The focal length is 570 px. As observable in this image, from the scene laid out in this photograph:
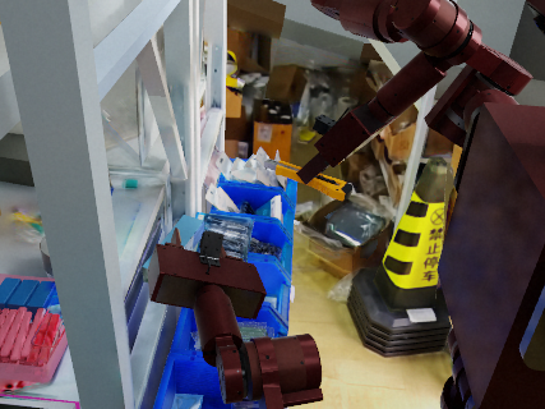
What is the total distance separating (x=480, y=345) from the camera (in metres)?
0.73

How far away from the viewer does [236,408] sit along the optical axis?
0.84m

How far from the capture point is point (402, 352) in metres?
2.15

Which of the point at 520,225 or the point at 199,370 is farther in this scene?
the point at 199,370

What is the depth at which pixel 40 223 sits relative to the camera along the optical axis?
0.90 metres

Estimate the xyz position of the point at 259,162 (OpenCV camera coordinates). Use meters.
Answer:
(-0.029, -0.094, 1.291)

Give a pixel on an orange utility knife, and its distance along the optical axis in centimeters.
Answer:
(345, 189), 86.1 centimeters

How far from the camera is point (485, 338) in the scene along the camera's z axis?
0.71 metres

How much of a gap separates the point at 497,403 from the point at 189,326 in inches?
19.03

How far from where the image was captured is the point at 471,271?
0.79m

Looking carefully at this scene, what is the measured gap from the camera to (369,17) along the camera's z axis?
78.7 centimetres

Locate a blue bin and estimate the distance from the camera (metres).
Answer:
(291, 197), 1.316 metres

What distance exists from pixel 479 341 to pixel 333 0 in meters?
0.55

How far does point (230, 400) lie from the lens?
572mm

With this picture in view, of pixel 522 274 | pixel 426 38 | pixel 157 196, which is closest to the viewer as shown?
pixel 522 274

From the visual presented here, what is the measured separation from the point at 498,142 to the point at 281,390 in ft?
1.35

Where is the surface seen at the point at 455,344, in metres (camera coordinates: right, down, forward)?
(0.292, 0.223, 0.917)

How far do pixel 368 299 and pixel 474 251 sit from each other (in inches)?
56.71

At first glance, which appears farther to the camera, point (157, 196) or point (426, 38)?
point (157, 196)
